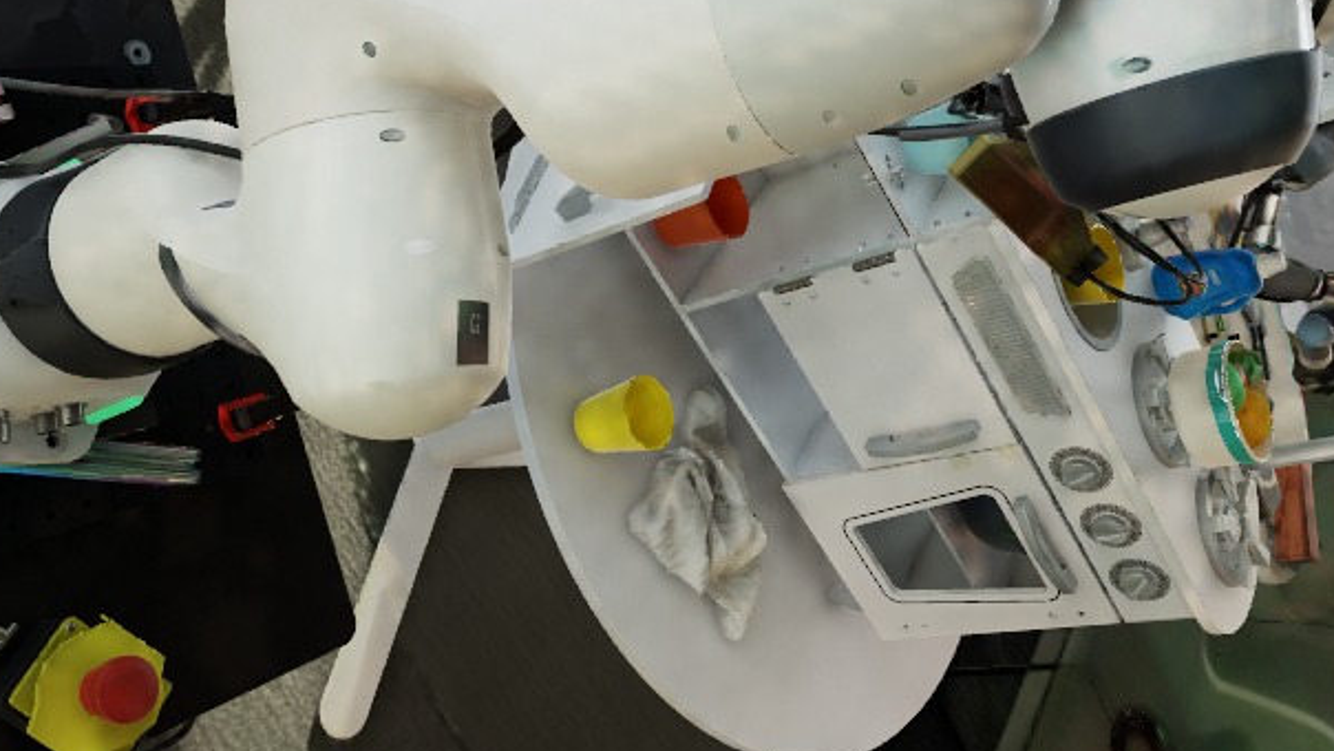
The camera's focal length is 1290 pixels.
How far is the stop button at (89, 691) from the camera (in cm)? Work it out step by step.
True span ≈ 9.5 cm
Endpoints: (20, 645), (147, 730)
Span in pixels = sqrt((147 - 20)^2 + (730 - 645)^2) = 153 px
Distance from the camera = focal length * true span / span in pixels = 1290 * 9.5 / 153 = 80.1 cm
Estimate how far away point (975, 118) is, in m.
1.113
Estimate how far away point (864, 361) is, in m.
1.314
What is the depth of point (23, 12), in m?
0.888
